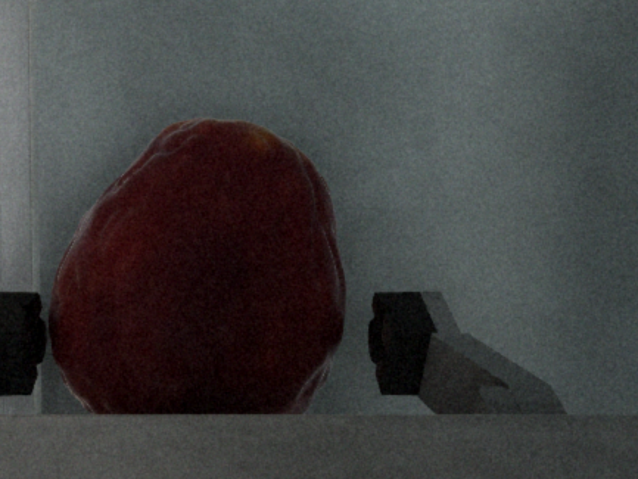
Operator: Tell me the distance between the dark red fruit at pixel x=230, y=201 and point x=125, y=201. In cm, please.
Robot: about 2.4 cm
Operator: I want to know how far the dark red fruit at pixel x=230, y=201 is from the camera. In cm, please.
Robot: about 13.8 cm
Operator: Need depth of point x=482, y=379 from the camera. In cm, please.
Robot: about 13.6 cm
